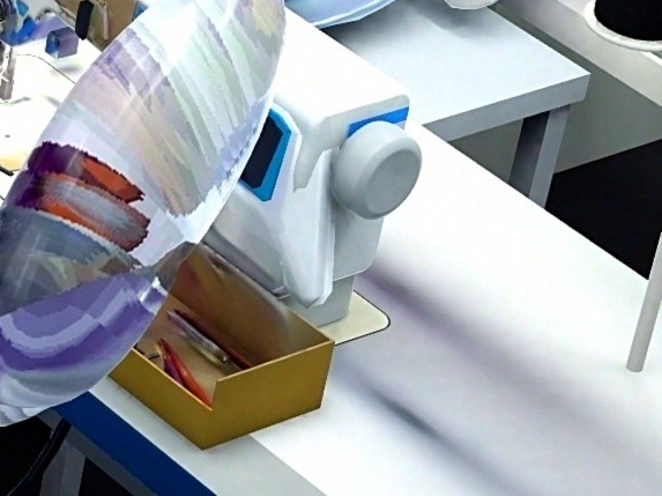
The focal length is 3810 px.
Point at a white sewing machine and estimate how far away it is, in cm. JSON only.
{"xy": [367, 187], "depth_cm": 284.6}
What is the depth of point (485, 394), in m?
2.945
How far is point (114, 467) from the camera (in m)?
3.351
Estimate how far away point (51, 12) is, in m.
3.073
